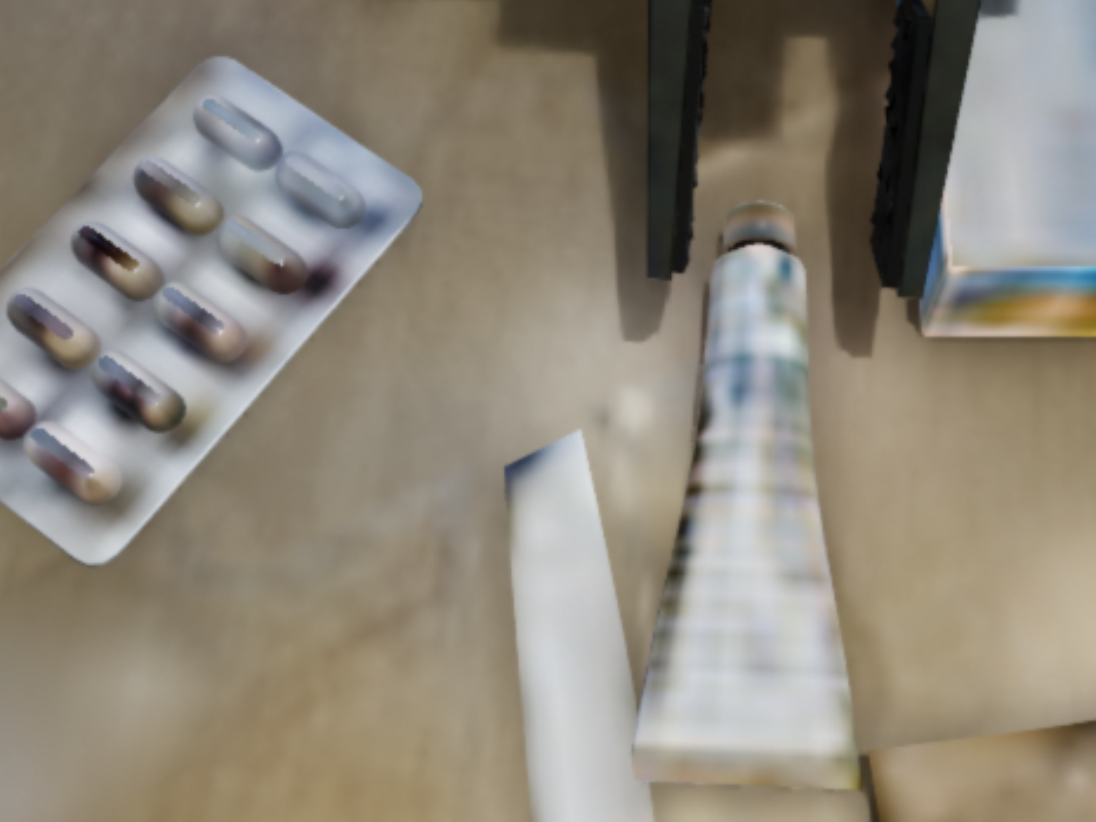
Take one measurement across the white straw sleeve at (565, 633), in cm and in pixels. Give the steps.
Actual size ≈ 1.8 cm
Endpoints: (516, 640), (622, 625)
Size in the image = √((622 - 516)² + (640 - 625)²) = 107 px
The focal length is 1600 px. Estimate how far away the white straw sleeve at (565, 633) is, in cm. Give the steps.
Distance = focal length × actual size / size in the image = 1600 × 1.8 / 107 = 26.9 cm
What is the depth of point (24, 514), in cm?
27.8
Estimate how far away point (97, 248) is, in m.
0.290
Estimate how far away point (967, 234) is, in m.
0.270
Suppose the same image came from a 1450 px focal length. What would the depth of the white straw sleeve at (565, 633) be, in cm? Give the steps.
Distance = focal length × actual size / size in the image = 1450 × 1.8 / 107 = 24.4 cm
